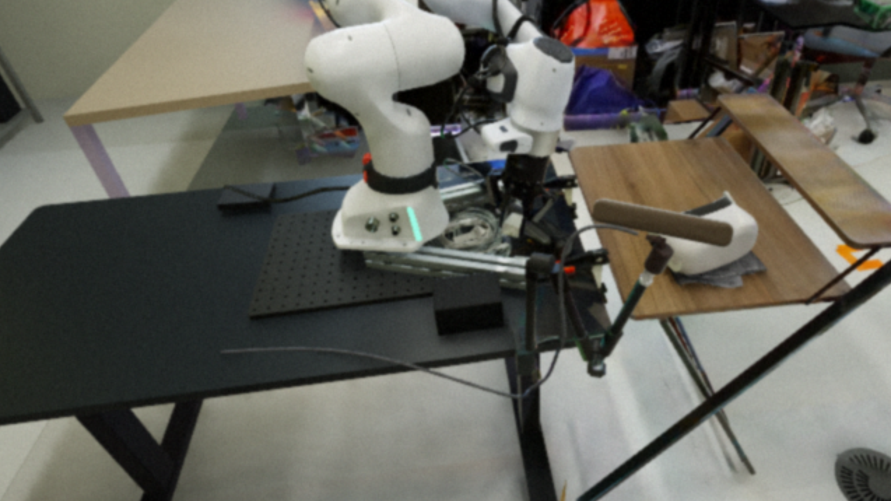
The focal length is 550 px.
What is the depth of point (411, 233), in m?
1.029
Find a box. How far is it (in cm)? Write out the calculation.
Position in the image: (460, 309)
Endpoints: (433, 308), (501, 298)
Size in pixels = √((501 − 433)² + (308 − 298)²) = 69 px
True size ≈ 11.4 cm
Distance from the camera = focal length × true size / size in pixels = 550 × 11.4 / 69 = 90.9 cm
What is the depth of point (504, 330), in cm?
96.3
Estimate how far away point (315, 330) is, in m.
0.976
